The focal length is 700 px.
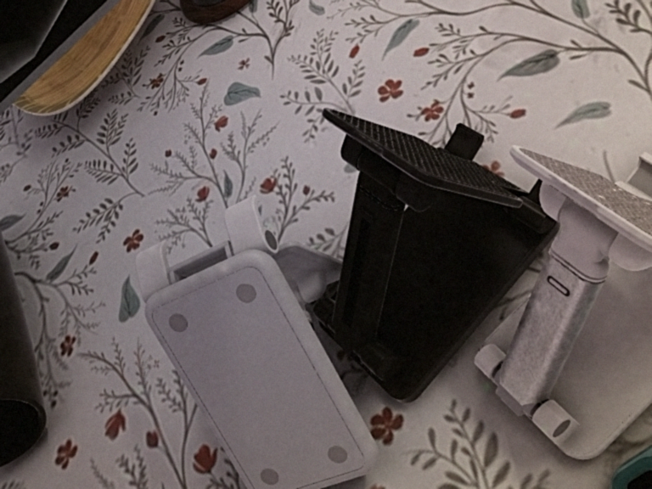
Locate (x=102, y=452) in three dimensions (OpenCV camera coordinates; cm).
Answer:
(-13.1, 12.1, 40.9)

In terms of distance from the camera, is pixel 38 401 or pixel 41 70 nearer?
pixel 41 70

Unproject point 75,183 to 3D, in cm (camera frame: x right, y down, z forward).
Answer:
(-19.5, -4.7, 54.5)

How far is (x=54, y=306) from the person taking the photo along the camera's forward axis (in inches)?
19.35

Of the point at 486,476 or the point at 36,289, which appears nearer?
the point at 486,476

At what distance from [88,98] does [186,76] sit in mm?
111

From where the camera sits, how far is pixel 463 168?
0.30m

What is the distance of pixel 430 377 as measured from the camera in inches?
12.59

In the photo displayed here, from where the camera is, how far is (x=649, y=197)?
290mm

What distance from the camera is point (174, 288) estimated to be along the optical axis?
0.968ft

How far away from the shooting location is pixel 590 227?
0.23 meters

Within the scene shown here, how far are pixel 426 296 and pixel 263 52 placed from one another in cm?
24.5

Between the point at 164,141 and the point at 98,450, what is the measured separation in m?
0.22

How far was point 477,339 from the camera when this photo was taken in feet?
1.05

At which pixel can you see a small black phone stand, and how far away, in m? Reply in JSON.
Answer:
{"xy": [381, 319], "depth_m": 0.342}

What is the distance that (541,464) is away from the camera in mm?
284

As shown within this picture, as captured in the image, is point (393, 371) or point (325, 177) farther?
point (325, 177)

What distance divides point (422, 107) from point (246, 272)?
169 mm
